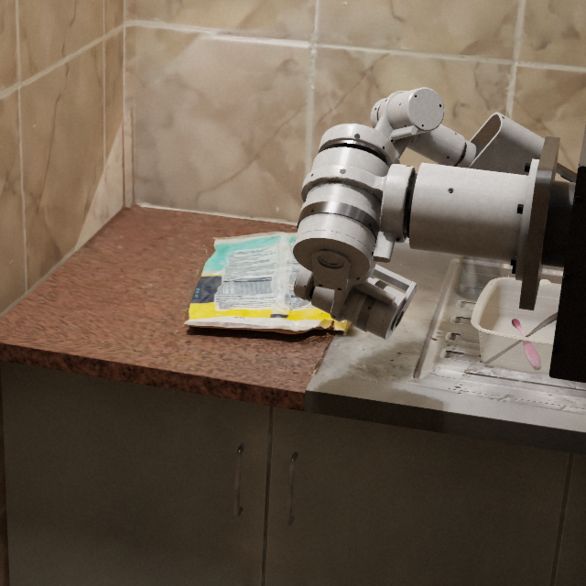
How do the spot at pixel [276, 436] and the spot at pixel [569, 218] compare, which is closer to the camera? the spot at pixel [569, 218]
Say the depth of the spot at pixel [408, 285]. Measure in metres. approx. 1.78 metres
In the actual world, the spot at pixel [569, 218] is how far from the spot at pixel [136, 564], in metres? approx. 1.05 metres
